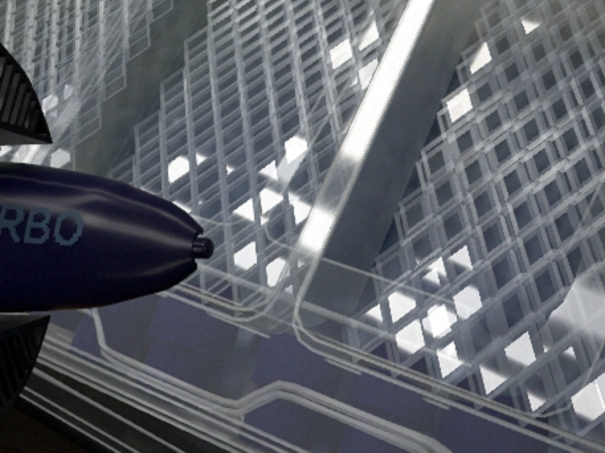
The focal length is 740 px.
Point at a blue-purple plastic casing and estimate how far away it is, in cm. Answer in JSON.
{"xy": [137, 251], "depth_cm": 16.3}
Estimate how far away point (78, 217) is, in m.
0.16
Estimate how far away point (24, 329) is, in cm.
16.4
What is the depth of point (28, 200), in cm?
16.5
